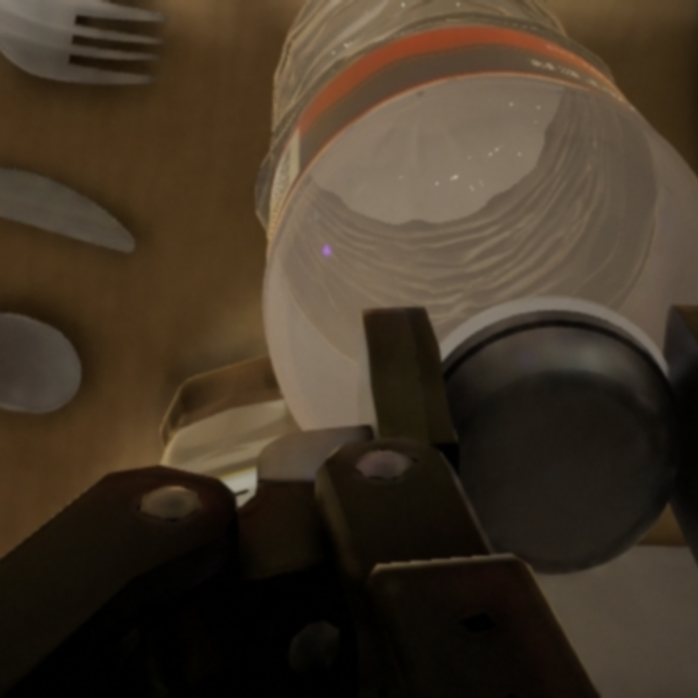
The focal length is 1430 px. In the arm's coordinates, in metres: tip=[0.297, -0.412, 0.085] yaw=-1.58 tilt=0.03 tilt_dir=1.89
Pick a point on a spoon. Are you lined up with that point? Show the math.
Spoon: pixel (4, 372)
Going straight down, the gripper lands at: (440, 57)
Offset right in the image ~ -0.131 m
Offset up in the image ~ -0.117 m
Image right, in the arm's axes = (cos(yaw), sin(yaw)) = (cos(-1.58), sin(-1.58)) = (-0.009, -1.000)
Image up, in the arm's axes = (-sin(yaw), cos(yaw)) = (1.000, -0.009)
Move = offset right * image right + offset up * image up = -0.131 * (-0.009, -1.000) + (-0.117) * (1.000, -0.009) = (-0.116, 0.132) m
Goal = tip + move = (0.297, -0.412) + (-0.116, 0.132) = (0.181, -0.280) m
Length of the move = sqrt((-0.116)**2 + 0.132**2) = 0.176 m
Lined up (within 0.02 m)? 0.176 >= 0.02, so no
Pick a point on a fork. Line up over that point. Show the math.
Fork: pixel (37, 39)
Going straight down, the gripper lands at: (440, 57)
Offset right in the image ~ -0.109 m
Offset up in the image ~ -0.008 m
Image right, in the arm's axes = (cos(yaw), sin(yaw)) = (cos(-1.58), sin(-1.58)) = (-0.009, -1.000)
Image up, in the arm's axes = (-sin(yaw), cos(yaw)) = (1.000, -0.009)
Move = offset right * image right + offset up * image up = -0.109 * (-0.009, -1.000) + (-0.008) * (1.000, -0.009) = (-0.007, 0.109) m
Goal = tip + move = (0.297, -0.412) + (-0.007, 0.109) = (0.290, -0.303) m
Length of the move = sqrt((-0.007)**2 + 0.109**2) = 0.109 m
Lined up to begin with (within 0.02 m)? 0.109 >= 0.02, so no
